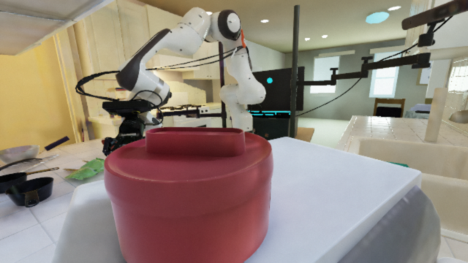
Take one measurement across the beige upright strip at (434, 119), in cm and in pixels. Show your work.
Physical size: about 28.0 cm
Edge pixels: (430, 142), (441, 87)
Size in the image = sqrt((441 - 430)^2 + (142 - 87)^2) = 56 px
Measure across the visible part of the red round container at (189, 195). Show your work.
Physical size: about 9.6 cm
Edge pixels: (107, 195), (270, 195)
Size in the image = 270 - 107 = 163 px
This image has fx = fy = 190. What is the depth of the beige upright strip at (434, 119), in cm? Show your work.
Distance = focal length * physical size / size in the image = 190 * 28.0 / 56 = 95.0 cm
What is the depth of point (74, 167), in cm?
78.8
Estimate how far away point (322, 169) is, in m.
0.240
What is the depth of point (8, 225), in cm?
45.4
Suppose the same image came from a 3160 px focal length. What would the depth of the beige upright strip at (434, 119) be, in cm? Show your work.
Distance = focal length * physical size / size in the image = 3160 * 28.0 / 56 = 1580.0 cm
